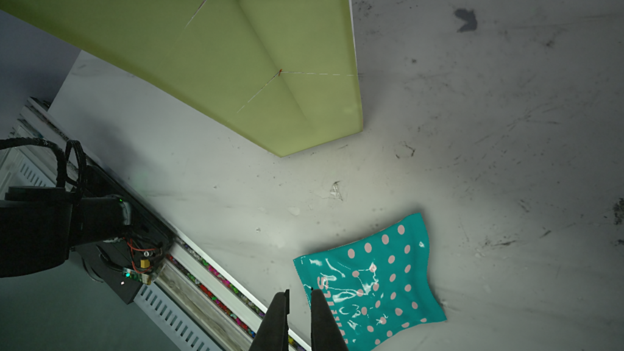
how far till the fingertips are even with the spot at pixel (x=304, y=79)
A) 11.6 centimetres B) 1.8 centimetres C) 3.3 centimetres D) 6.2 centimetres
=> A) 11.6 centimetres
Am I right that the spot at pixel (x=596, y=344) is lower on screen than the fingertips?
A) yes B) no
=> A) yes
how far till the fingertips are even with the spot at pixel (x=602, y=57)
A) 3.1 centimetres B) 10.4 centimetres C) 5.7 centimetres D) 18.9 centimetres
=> D) 18.9 centimetres
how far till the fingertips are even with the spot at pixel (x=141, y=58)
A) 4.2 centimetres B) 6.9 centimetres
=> A) 4.2 centimetres
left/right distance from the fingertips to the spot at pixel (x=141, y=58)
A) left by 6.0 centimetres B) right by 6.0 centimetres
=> A) left by 6.0 centimetres
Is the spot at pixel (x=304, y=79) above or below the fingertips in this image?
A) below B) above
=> B) above
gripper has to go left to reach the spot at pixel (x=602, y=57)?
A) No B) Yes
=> A) No
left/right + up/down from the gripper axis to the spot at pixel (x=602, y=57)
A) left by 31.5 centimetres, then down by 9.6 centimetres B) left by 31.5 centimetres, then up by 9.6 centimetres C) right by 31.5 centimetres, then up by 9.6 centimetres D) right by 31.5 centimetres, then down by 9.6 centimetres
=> C) right by 31.5 centimetres, then up by 9.6 centimetres
